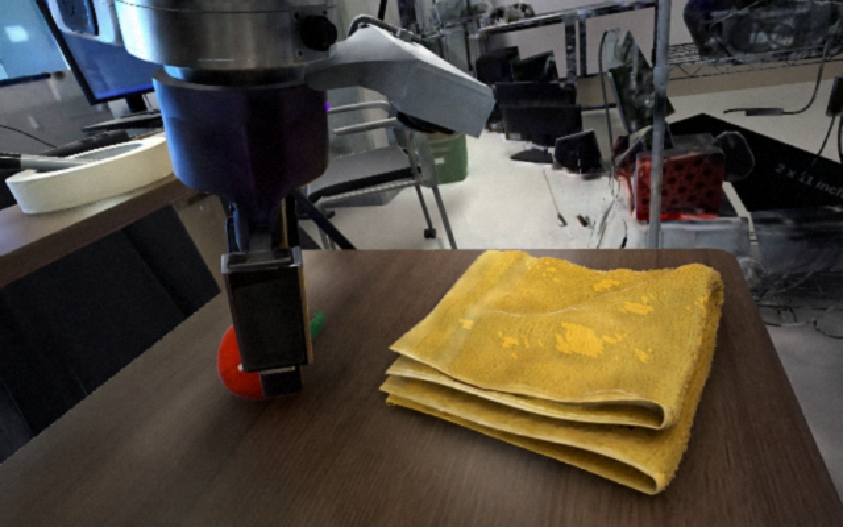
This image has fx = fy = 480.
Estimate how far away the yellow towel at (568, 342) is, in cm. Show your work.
Real size ~ 16.9 cm
Edges: (441, 299), (701, 388)
Size in the image = sqrt((701 - 441)**2 + (388 - 299)**2) = 275 px
Depth = focal length * real size / size in the image = 480 * 16.9 / 275 = 29.5 cm
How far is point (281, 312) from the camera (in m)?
0.211
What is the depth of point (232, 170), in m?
0.208
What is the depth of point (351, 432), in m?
0.280
